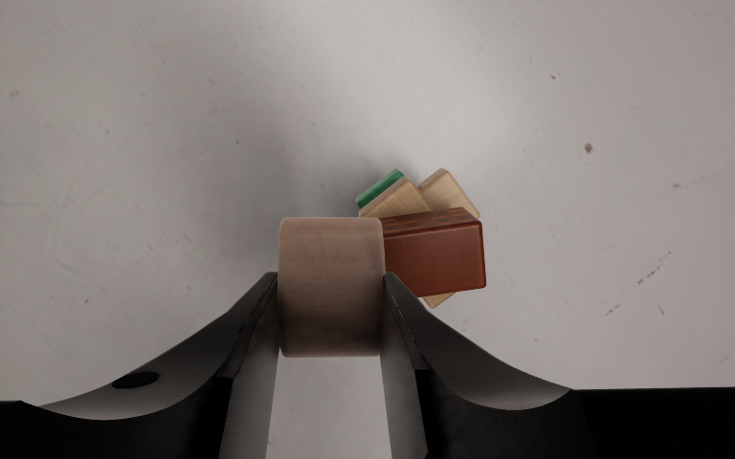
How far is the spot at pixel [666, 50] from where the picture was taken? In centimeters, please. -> roughly 32.9 cm
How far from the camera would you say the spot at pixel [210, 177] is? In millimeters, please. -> roughly 332 mm
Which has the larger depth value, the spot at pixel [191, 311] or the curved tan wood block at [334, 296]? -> the spot at pixel [191, 311]
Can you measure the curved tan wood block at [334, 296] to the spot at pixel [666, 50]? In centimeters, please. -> roughly 32.3 cm
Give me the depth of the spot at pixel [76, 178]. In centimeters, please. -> roughly 32.6 cm
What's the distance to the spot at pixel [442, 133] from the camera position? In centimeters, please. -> roughly 33.4 cm
